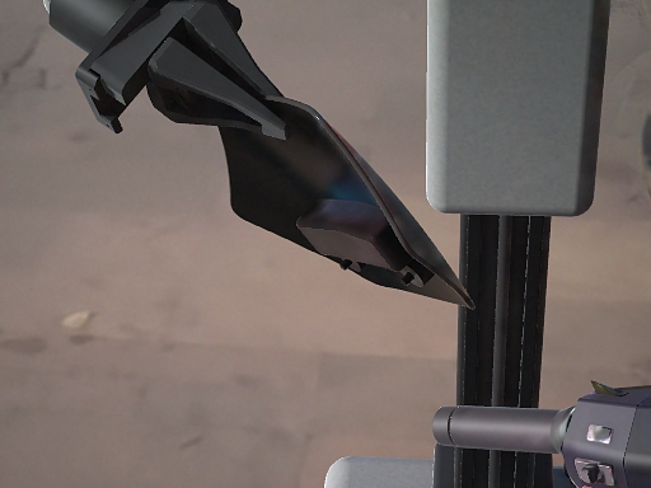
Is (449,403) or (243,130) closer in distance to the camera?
(243,130)

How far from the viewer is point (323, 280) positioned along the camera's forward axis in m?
2.766

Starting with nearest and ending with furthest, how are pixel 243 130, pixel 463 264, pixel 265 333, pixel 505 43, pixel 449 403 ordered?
1. pixel 243 130
2. pixel 505 43
3. pixel 463 264
4. pixel 449 403
5. pixel 265 333

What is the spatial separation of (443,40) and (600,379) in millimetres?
1268

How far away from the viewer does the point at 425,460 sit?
2.082 m

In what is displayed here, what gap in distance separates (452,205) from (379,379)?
108.8 cm

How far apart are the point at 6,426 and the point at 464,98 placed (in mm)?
1335

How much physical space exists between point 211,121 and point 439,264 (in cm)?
15.1

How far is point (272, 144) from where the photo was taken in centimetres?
81.6

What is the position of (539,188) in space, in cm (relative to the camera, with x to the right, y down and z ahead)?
(21.4, -5.5, 145.2)

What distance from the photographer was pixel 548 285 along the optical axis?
2728 mm

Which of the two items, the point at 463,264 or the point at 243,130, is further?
the point at 463,264

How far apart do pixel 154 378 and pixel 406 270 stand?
1.815 metres

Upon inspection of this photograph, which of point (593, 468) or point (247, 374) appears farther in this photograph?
point (247, 374)

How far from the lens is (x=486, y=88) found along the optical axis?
54.82 inches

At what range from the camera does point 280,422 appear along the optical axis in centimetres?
244.6

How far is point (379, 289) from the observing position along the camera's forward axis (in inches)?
107.76

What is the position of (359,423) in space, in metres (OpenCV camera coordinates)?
(0.056, 0.301, 2.437)

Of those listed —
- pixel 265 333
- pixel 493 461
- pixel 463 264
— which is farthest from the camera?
pixel 265 333

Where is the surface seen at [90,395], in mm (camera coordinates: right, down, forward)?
(-406, 263, 2519)

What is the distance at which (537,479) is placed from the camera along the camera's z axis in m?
1.919

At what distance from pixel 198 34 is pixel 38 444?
1.769 metres

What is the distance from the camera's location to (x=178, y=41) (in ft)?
2.528
